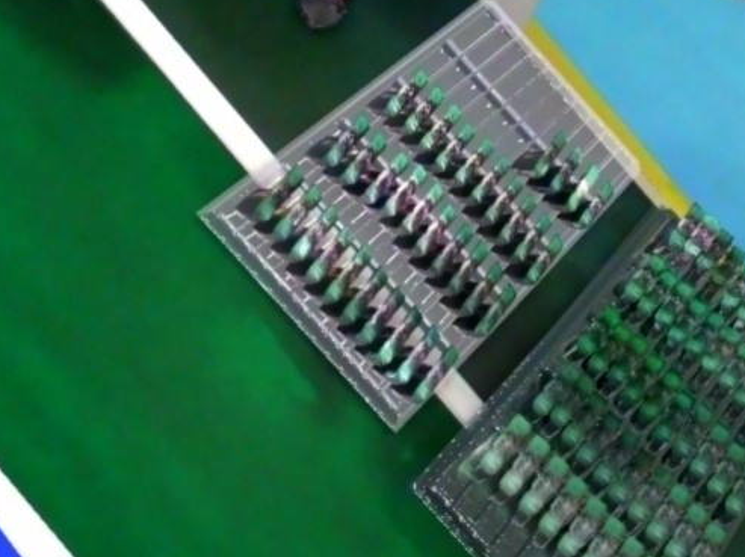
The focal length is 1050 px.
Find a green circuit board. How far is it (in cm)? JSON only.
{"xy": [435, 267], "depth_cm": 121.0}
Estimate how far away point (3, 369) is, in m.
1.022
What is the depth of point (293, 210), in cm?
115.3
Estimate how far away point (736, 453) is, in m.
1.228
